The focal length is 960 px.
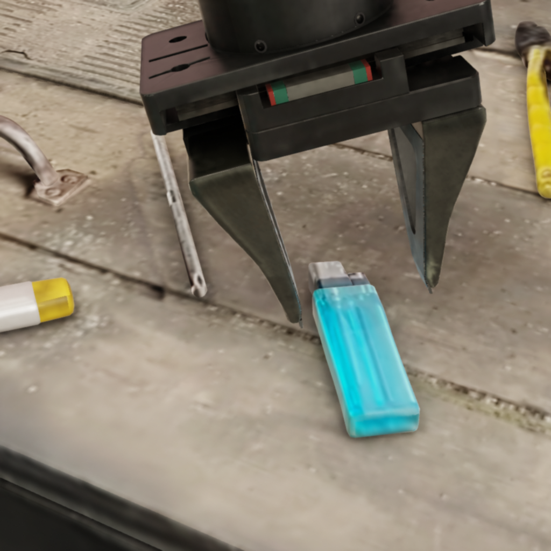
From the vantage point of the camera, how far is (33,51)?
21.51 inches

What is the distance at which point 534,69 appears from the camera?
520 mm

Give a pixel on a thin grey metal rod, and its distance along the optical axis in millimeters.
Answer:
[173, 197], 420 millimeters

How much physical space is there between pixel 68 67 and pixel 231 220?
0.915ft

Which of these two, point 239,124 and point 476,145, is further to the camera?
point 239,124

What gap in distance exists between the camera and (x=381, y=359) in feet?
1.07

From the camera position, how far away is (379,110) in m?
0.27

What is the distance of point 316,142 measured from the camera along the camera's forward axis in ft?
0.90

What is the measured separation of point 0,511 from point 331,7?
204mm

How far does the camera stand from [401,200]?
338 millimetres

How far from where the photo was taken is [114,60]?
537mm

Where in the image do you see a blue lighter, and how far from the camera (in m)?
[361,391], 0.315 m

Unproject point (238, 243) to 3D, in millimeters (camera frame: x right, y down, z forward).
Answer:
(-12, -10, 297)

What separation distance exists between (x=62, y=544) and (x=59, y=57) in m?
0.31

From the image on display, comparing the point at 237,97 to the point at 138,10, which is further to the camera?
the point at 138,10

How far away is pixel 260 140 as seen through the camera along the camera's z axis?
0.890 feet

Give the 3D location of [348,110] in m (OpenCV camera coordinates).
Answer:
(0.021, -0.046, 0.270)

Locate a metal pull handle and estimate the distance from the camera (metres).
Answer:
(48, 190), 0.433 metres

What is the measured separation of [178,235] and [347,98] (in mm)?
148
